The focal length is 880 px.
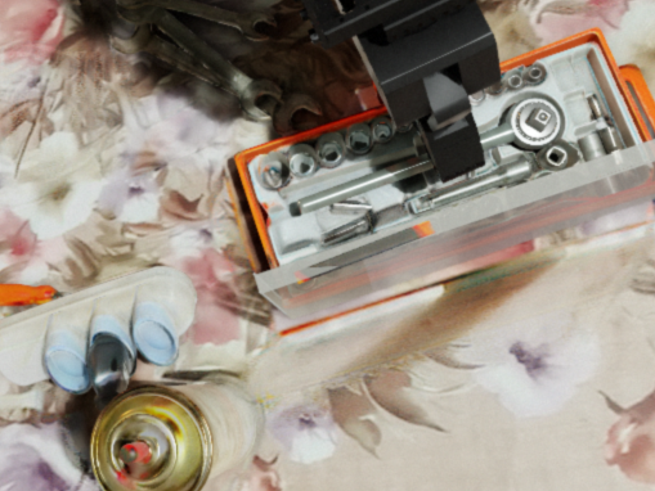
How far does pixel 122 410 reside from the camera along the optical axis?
41.3 centimetres

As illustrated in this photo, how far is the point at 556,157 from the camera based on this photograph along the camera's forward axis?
0.58 m

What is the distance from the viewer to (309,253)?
22.14 inches

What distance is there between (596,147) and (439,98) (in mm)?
178

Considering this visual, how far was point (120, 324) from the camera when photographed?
0.54 m

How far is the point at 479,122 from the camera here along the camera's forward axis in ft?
1.86

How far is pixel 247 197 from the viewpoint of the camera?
57.1 cm

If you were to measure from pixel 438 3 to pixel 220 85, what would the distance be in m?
0.25

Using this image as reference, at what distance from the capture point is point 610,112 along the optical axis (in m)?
0.57

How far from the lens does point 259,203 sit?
592 mm

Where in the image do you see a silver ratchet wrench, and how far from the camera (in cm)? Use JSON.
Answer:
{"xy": [542, 115], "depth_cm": 54.8}

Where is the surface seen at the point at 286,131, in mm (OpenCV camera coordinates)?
(-28, -77, 596)

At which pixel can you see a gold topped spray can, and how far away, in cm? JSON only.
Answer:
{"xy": [206, 435], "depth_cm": 41.8}

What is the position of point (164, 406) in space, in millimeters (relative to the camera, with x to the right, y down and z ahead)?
(-77, 75, 412)
